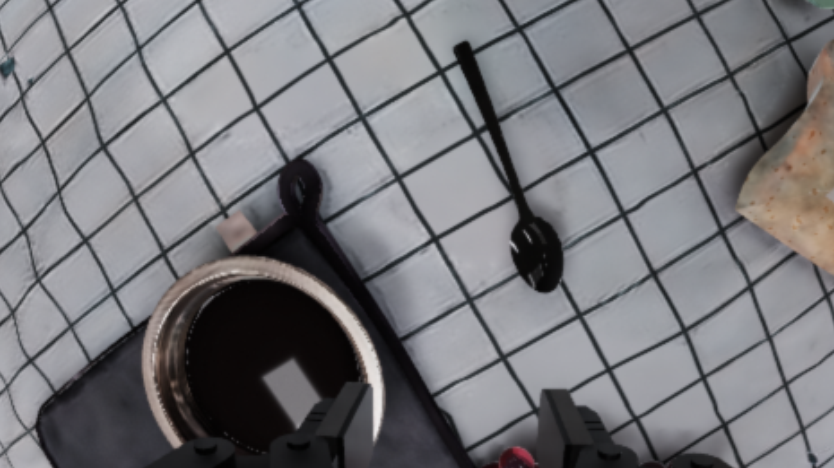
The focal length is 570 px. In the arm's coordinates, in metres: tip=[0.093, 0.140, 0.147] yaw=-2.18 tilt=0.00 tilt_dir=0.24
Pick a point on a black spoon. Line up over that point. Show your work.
Black spoon: at (537, 251)
Going straight down, the gripper lands at: (462, 300)
Error right in the image ≈ 0.039 m
Error up in the image ≈ 0.028 m
Image right, in the arm's axes = (cos(yaw), sin(yaw)) = (cos(-2.18), sin(-2.18)) = (-0.572, -0.820)
Image up, in the arm's axes = (-sin(yaw), cos(yaw)) = (0.820, -0.572)
Move = error right · image right + error up · image up = 0.039 · (-0.572, -0.820) + 0.028 · (0.820, -0.572) = (0.001, -0.048) m
Goal = tip + move = (0.093, 0.140) + (0.001, -0.048) = (0.094, 0.092) m
Distance to move = √(0.001² + (-0.048)²) = 0.048 m
Lined up before the move (within 0.02 m)? 0.048 ≥ 0.02, so no
